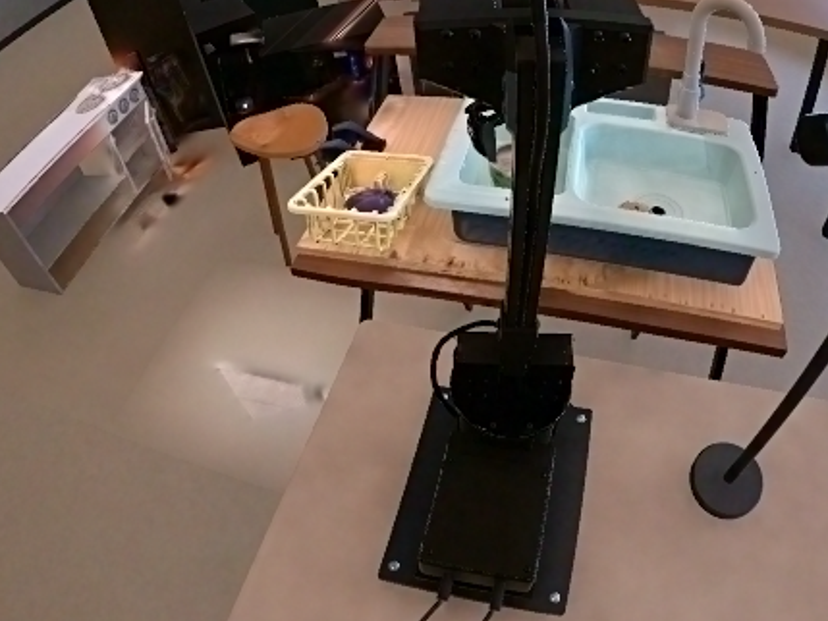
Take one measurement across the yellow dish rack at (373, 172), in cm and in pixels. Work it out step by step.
Actual size ≈ 13.7 cm
Edges: (299, 192), (412, 204)
Size in the image = √((412 - 299)² + (204 - 192)²) = 114 px
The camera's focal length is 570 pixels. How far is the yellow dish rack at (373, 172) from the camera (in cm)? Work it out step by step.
Distance = focal length · actual size / size in the image = 570 · 13.7 / 114 = 68.5 cm
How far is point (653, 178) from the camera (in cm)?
64.5
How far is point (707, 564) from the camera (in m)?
0.40
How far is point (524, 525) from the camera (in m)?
0.40
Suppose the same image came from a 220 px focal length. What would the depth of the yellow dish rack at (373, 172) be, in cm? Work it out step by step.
Distance = focal length · actual size / size in the image = 220 · 13.7 / 114 = 26.4 cm
